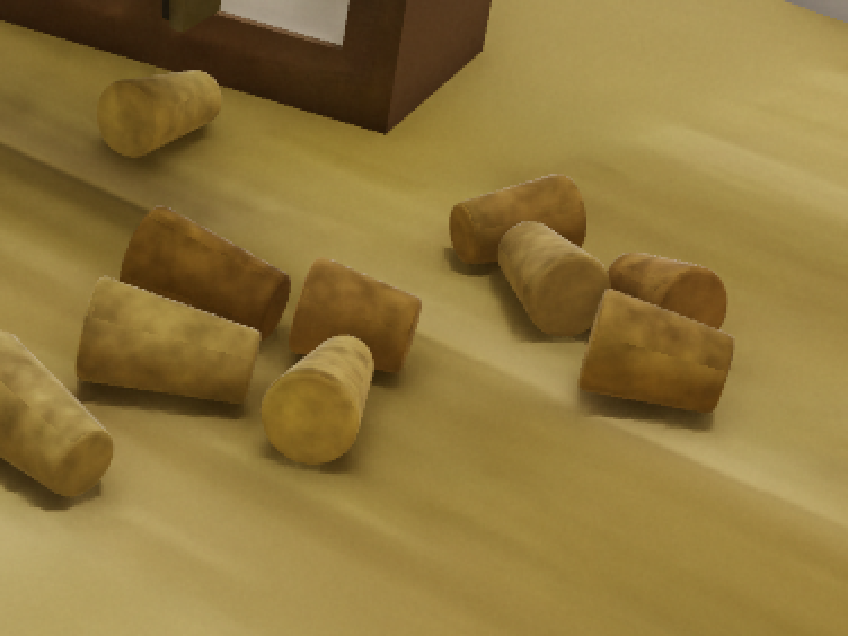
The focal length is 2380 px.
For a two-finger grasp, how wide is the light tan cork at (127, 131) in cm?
Roughly 1.8 cm.
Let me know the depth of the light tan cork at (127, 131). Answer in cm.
Depth: 61.4 cm.
